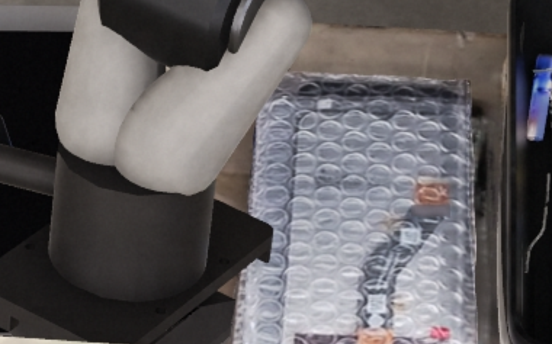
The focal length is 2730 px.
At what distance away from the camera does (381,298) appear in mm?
1084

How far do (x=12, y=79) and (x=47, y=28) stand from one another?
0.132 ft

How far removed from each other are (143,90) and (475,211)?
24.3cm

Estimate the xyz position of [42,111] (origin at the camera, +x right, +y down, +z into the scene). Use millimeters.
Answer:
(-100, -26, 1165)

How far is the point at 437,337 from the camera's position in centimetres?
107.1

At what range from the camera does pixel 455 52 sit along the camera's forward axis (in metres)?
1.194

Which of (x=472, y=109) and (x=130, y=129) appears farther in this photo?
(x=472, y=109)

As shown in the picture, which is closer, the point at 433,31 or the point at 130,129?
the point at 130,129

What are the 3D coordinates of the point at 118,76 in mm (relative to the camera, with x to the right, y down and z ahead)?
(-54, -33, 937)

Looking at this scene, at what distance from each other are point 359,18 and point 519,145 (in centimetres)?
59.2

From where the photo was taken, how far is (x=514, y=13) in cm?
114.1

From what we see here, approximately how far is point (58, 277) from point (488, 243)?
0.236 metres

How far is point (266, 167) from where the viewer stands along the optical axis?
1.131 meters

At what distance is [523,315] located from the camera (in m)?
1.083

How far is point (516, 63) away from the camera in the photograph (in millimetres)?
1126

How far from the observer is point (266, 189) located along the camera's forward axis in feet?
3.685

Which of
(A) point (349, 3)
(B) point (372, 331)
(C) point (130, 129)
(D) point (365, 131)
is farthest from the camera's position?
(A) point (349, 3)
